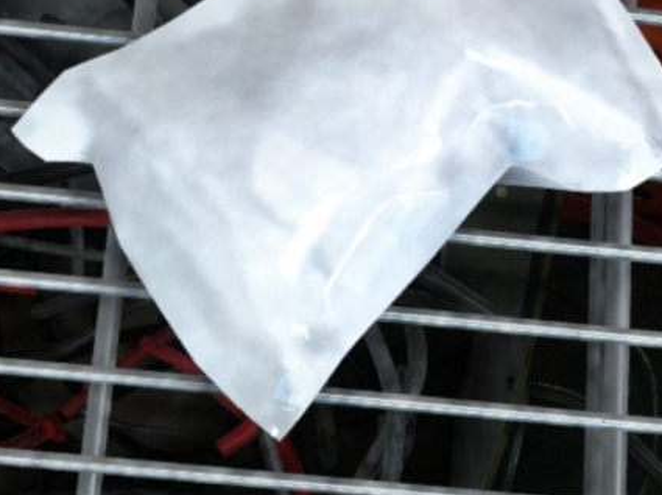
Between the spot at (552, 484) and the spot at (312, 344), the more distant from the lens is the spot at (552, 484).
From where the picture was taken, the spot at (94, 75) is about 357 mm away.
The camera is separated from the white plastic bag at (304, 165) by 333 mm.
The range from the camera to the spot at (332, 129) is 334 mm.
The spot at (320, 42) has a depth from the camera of 348 mm.
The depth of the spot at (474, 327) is 367 mm.
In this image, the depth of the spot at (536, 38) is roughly 335 mm.
